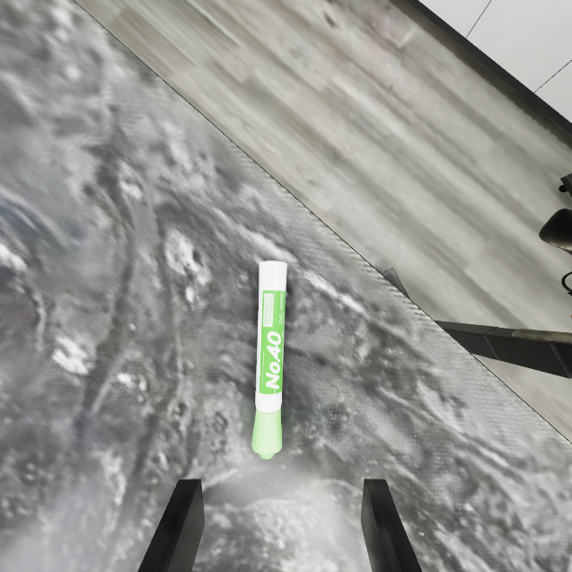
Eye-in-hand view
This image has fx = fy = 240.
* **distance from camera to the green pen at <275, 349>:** 147 millimetres
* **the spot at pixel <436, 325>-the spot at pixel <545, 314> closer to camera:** the spot at pixel <436, 325>
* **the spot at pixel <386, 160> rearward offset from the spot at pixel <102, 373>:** 1027 millimetres
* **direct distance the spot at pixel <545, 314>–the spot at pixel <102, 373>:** 1663 millimetres
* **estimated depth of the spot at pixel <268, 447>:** 141 millimetres
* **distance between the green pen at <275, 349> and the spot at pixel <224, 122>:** 1401 millimetres
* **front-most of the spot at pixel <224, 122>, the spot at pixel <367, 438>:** the spot at pixel <367, 438>
